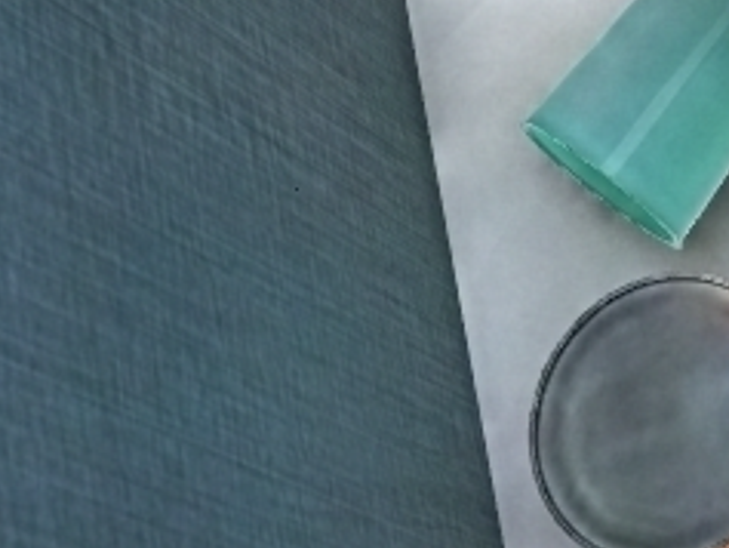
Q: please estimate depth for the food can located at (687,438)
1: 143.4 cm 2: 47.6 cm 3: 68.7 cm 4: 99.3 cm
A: 2
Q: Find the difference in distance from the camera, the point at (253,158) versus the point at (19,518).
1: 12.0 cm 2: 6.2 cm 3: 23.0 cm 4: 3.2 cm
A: 1
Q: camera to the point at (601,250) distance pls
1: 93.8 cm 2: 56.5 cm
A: 2
